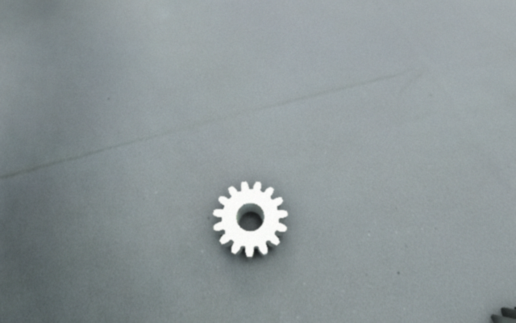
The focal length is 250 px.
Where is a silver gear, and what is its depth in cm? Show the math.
Pixel: (234, 230)
Edge pixels: (222, 245), (271, 199)
Apparent size = sqrt((271 - 222)**2 + (245 - 199)**2) = 67 px
Actual size ~ 3.6 cm
Distance from the camera = focal length * actual size / apparent size = 250 * 3.6 / 67 = 13.4 cm
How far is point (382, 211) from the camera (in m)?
0.166
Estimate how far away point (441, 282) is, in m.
0.151
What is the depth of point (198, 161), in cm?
17.8
